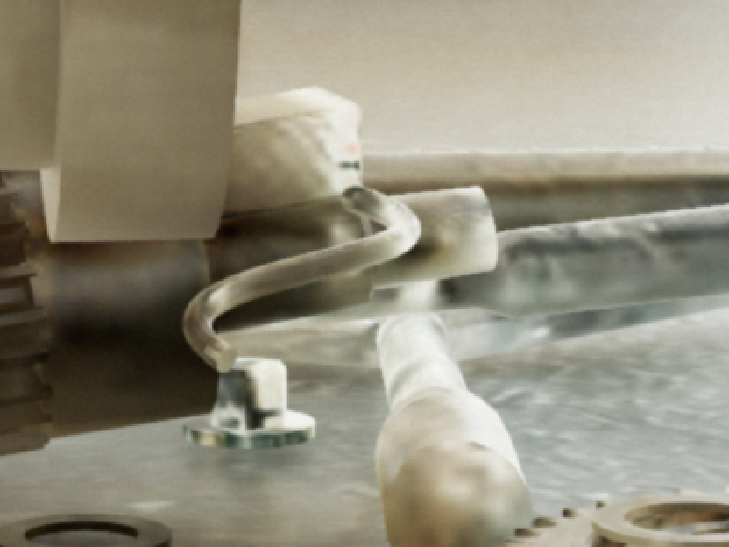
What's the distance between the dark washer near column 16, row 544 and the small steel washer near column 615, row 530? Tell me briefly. It comes to 9.4cm.
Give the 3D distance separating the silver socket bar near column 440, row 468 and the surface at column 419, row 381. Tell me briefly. Around 6.6cm.
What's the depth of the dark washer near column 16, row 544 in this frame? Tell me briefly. Depth: 53.4cm.
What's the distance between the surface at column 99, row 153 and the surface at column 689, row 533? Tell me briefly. That's roughly 15.2cm.
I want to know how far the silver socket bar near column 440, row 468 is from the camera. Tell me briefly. Roughly 51.0cm.
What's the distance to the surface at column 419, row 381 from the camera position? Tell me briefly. About 57.6cm from the camera.
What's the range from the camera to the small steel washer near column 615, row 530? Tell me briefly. Looks like 47.1cm.
